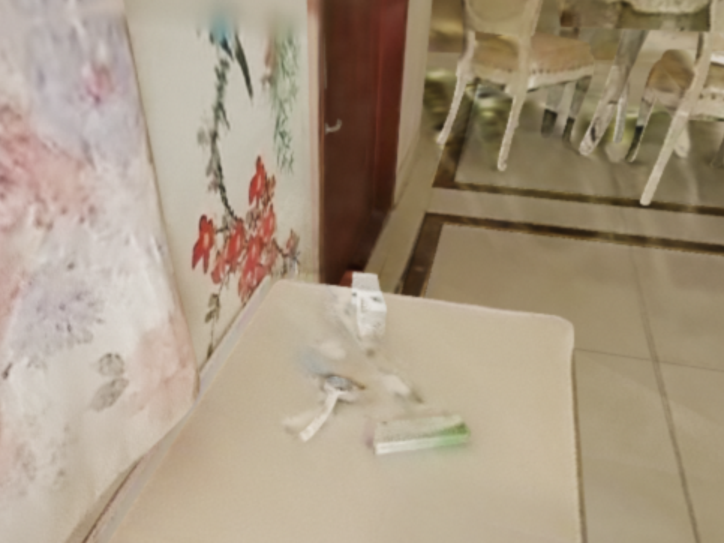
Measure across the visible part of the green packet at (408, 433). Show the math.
Real size ≈ 11.1 cm
Edge pixels: (375, 438), (467, 426)
Size in the image = √((467 - 375)² + (438 - 426)²) = 93 px
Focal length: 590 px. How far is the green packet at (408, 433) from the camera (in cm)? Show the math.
Distance from the camera = focal length · real size / size in the image = 590 · 11.1 / 93 = 70.4 cm
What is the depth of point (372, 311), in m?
0.822
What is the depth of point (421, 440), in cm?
67.8
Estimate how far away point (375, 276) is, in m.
0.885
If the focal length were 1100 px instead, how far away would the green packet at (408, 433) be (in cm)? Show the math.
Distance from the camera = focal length · real size / size in the image = 1100 · 11.1 / 93 = 131.3 cm
